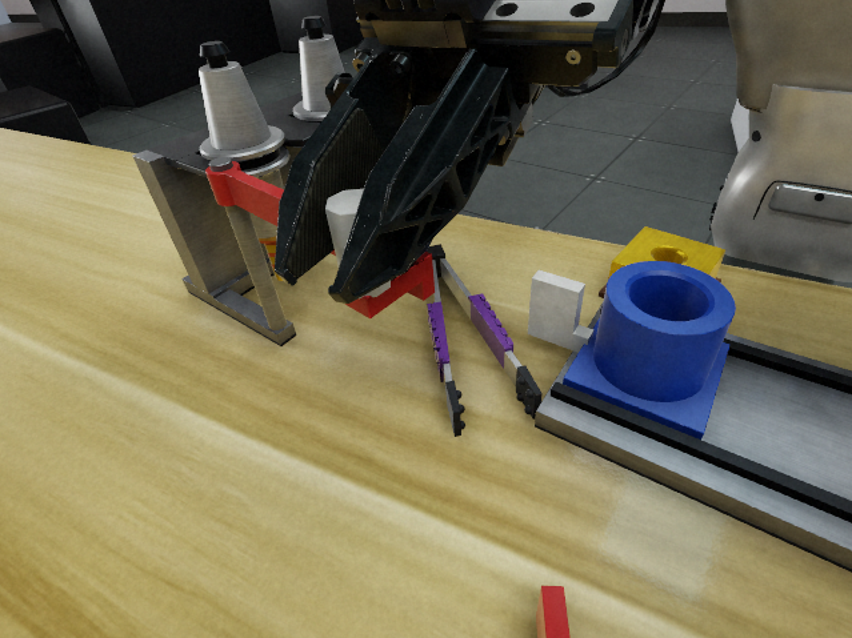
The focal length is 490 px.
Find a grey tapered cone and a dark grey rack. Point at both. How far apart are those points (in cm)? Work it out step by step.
Grey tapered cone: at (248, 127), depth ≈ 24.6 cm
Dark grey rack: at (211, 228), depth ≈ 29.6 cm
Difference in the image plane ≈ 6.0 cm
Depth difference = 29.6 - 24.6 = 5.0 cm
Total distance = √(difference in the image plane² + depth difference²) = √(6.0² + 5.0²) = 7.8 cm
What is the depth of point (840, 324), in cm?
27.0
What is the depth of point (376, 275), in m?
0.128
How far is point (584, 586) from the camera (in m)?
0.177
